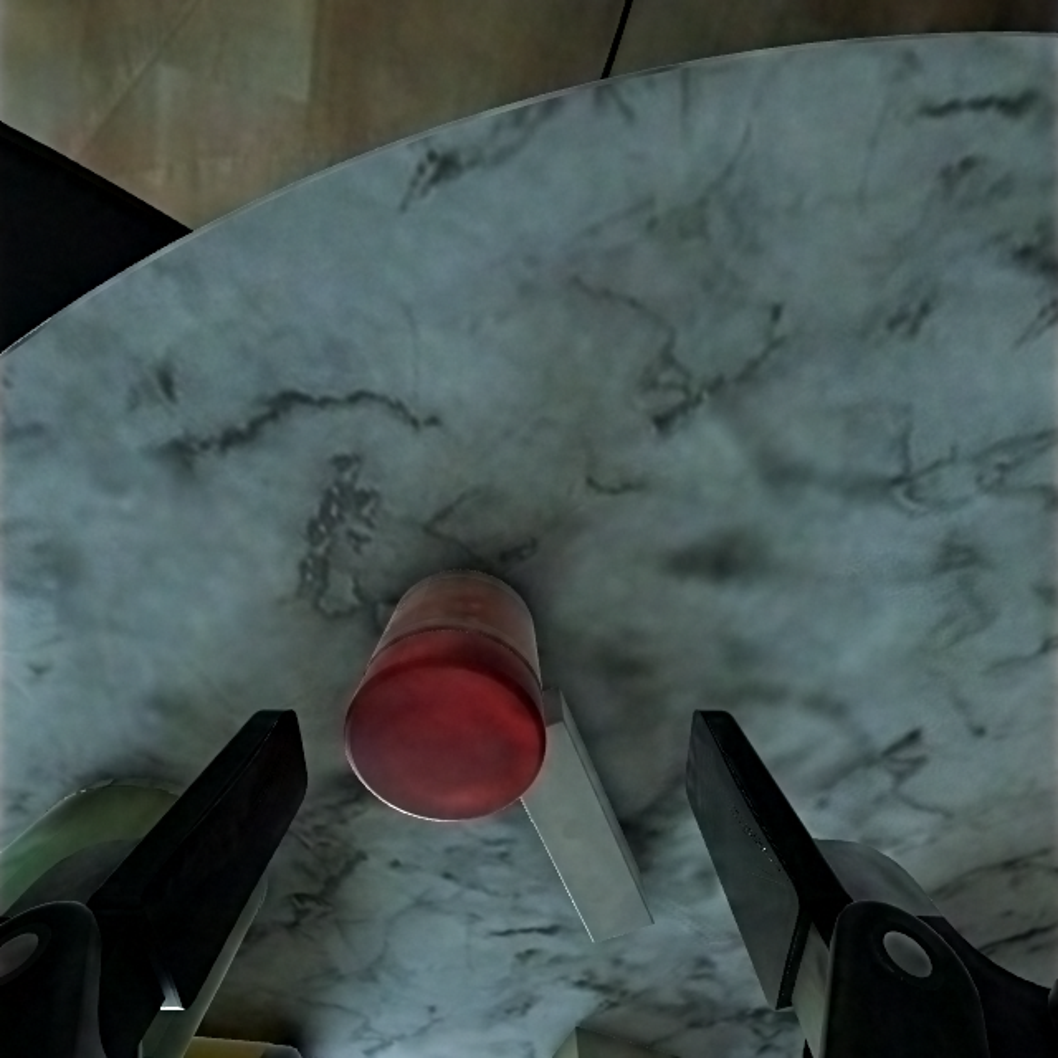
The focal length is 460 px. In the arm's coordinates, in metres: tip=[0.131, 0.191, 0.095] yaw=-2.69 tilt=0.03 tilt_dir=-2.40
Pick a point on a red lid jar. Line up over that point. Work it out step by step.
Red lid jar: pixel (463, 604)
Going straight down, the gripper lands at: (502, 619)
Offset right in the image ≈ -0.009 m
Offset up in the image ≈ 0.019 m
Image right, in the arm's axes = (cos(yaw), sin(yaw)) = (cos(-2.69), sin(-2.69)) = (-0.900, -0.436)
Image up, in the arm's axes = (-sin(yaw), cos(yaw)) = (0.436, -0.900)
Move = offset right · image right + offset up · image up = -0.009 · (-0.900, -0.436) + 0.019 · (0.436, -0.900) = (0.016, -0.013) m
Goal = tip + move = (0.131, 0.191) + (0.016, -0.013) = (0.147, 0.178) m
Distance to move = √(0.016² + (-0.013)²) = 0.021 m
Already lined up (within 0.02 m)? 0.021 ≥ 0.02, so no
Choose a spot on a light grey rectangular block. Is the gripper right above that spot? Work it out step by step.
Light grey rectangular block: pixel (589, 843)
Going straight down, the gripper lands at: (502, 619)
Offset right in the image ≈ 0.027 m
Offset up in the image ≈ -0.074 m
Image right, in the arm's axes = (cos(yaw), sin(yaw)) = (cos(-2.69), sin(-2.69)) = (-0.900, -0.436)
Image up, in the arm's axes = (-sin(yaw), cos(yaw)) = (0.436, -0.900)
Move = offset right · image right + offset up · image up = 0.027 · (-0.900, -0.436) + (-0.074) · (0.436, -0.900) = (-0.057, 0.055) m
Goal = tip + move = (0.131, 0.191) + (-0.057, 0.055) = (0.074, 0.246) m
Distance to move = √((-0.057)² + 0.055²) = 0.079 m
Lined up (within 0.02 m)? 0.079 ≥ 0.02, so no
